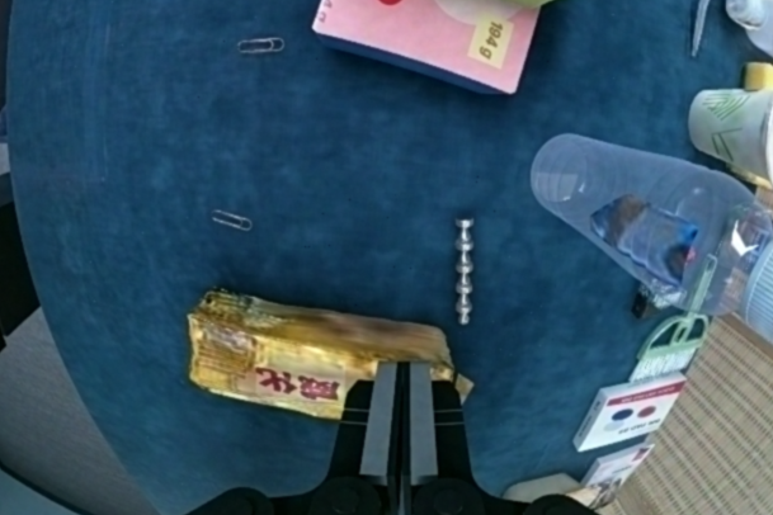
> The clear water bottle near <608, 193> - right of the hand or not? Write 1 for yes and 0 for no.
1
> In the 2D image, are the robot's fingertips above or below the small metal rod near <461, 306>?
below
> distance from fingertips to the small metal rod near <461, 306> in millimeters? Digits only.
158
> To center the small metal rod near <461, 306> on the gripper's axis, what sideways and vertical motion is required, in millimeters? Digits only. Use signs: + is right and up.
[34, -61]
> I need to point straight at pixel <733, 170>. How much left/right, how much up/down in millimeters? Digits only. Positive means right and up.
[290, 33]
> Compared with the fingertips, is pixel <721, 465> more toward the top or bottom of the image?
bottom
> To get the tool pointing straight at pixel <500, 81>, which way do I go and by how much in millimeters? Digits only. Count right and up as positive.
[42, 82]
